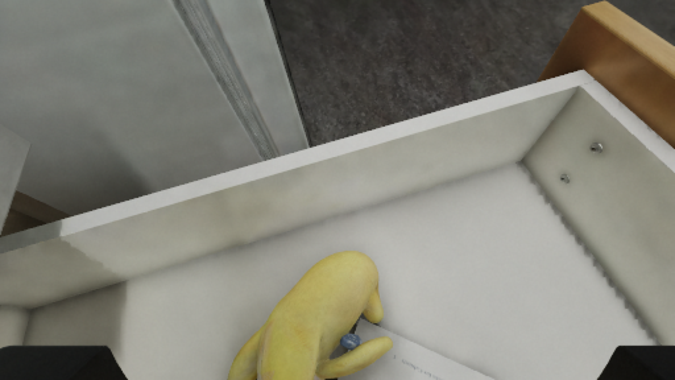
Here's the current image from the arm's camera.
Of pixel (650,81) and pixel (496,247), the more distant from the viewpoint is pixel (496,247).
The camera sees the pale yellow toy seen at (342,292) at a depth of 19 cm.
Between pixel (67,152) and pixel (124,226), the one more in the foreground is pixel (124,226).
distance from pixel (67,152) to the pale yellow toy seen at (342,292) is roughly 29 cm
